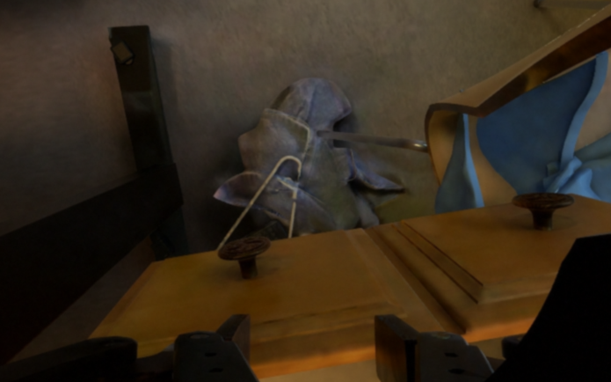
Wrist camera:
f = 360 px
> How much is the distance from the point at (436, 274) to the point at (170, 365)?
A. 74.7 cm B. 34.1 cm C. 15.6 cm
C. 15.6 cm
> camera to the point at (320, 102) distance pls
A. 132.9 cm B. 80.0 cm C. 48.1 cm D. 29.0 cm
B. 80.0 cm
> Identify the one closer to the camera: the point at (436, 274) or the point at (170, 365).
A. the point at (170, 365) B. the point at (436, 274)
A. the point at (170, 365)
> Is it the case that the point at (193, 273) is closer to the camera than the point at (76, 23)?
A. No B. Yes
B. Yes
